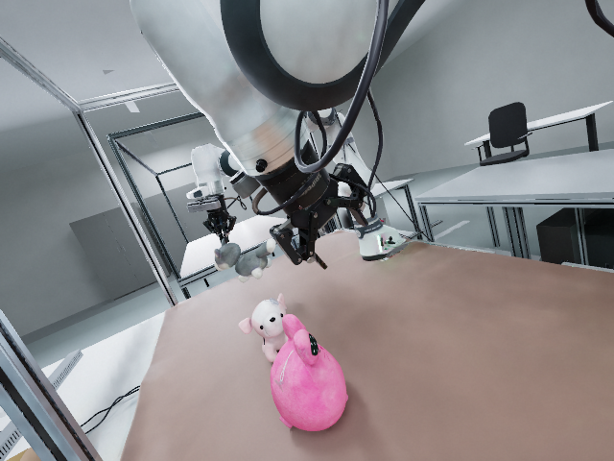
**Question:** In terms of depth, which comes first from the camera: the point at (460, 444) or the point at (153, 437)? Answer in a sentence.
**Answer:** That's the point at (460, 444).

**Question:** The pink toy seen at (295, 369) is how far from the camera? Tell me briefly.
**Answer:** About 0.530 m.

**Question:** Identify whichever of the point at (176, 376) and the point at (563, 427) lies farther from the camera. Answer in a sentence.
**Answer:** My answer is the point at (176, 376).

